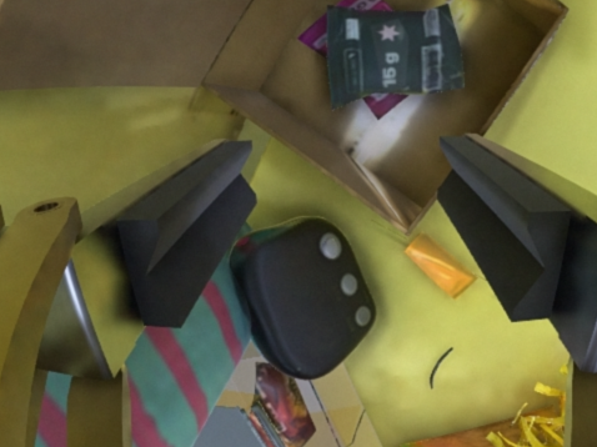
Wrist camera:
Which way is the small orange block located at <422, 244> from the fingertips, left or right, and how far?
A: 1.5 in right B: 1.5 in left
A: 1.5 in right
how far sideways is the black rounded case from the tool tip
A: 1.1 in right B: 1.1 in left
B: 1.1 in left
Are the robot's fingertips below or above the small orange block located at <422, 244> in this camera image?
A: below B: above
B: above
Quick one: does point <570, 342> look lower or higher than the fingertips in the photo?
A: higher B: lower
B: lower
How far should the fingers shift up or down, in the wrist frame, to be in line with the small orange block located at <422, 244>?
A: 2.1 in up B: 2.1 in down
B: 2.1 in down
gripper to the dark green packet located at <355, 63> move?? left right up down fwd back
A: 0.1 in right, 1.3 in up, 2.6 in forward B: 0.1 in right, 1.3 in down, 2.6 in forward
A: 0.1 in right, 1.3 in up, 2.6 in forward
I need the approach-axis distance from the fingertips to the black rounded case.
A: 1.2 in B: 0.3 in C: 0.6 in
A: 1.2 in
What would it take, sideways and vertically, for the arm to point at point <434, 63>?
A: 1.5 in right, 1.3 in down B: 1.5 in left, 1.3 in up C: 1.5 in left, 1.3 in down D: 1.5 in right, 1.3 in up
D: 1.5 in right, 1.3 in up
